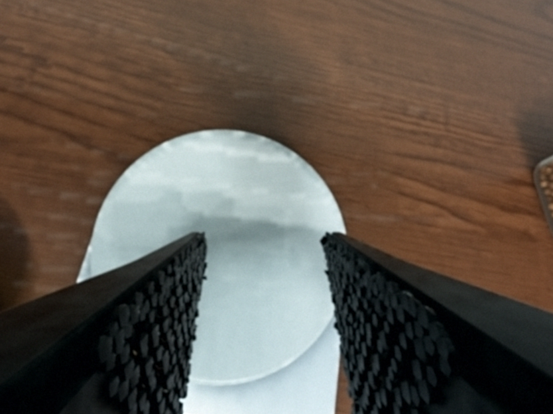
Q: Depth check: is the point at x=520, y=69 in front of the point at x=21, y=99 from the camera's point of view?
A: no
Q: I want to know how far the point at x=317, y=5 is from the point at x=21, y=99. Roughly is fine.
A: approx. 25 cm
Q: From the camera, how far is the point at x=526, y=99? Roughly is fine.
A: approx. 28 cm
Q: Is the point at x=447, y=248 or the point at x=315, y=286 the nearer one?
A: the point at x=315, y=286
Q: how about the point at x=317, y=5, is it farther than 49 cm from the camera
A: no
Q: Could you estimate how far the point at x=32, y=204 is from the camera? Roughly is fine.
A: approx. 17 cm
